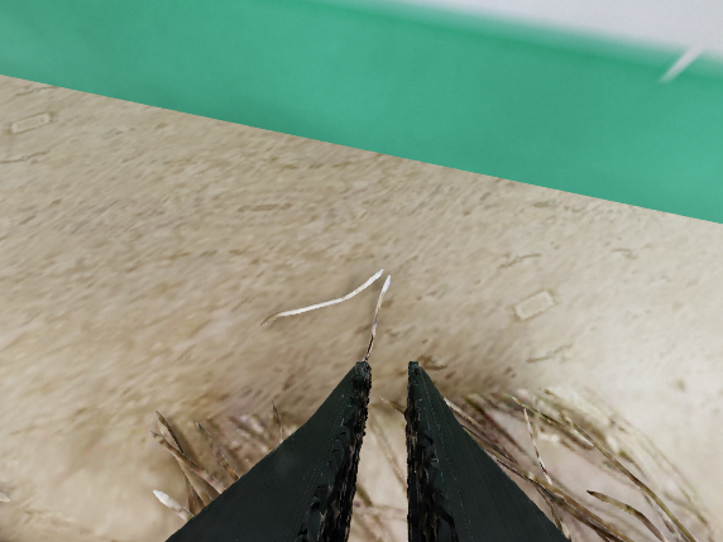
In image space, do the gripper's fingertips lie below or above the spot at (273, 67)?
below
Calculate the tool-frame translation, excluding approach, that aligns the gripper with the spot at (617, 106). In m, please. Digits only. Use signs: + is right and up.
0.11, 0.09
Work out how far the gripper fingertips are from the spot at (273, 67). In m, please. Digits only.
0.18
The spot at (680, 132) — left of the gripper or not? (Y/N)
N
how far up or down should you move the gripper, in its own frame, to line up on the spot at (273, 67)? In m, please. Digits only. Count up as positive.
0.11
